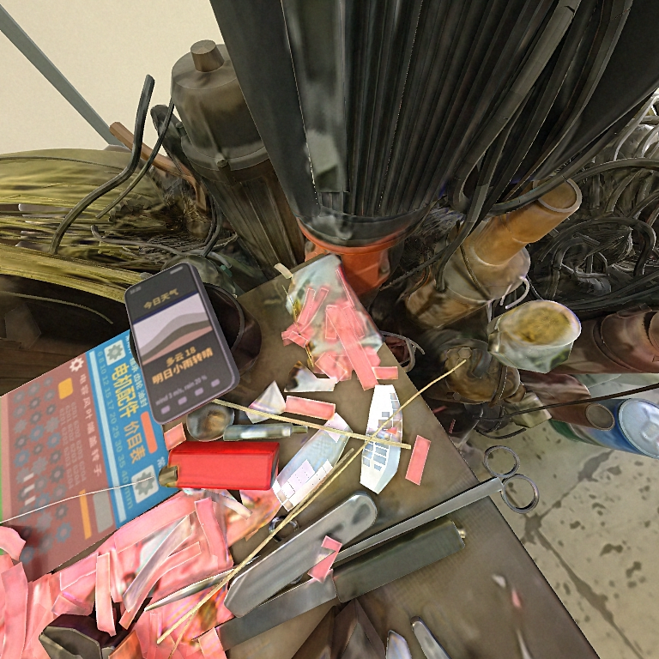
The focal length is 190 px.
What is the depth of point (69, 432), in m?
0.23
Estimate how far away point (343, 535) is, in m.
0.18
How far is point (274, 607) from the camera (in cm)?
17.4
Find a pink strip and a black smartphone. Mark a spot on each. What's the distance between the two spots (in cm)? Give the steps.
Pink strip: pixel (154, 562), depth ≈ 18.3 cm
Black smartphone: pixel (166, 330), depth ≈ 18.7 cm
Offset in the image plane ≈ 21.9 cm
Depth offset = 18.7 - 18.3 = 0.4 cm
Straight-line distance = sqrt(offset in the image plane^2 + depth offset^2) = sqrt(21.9^2 + 0.4^2) = 21.9 cm
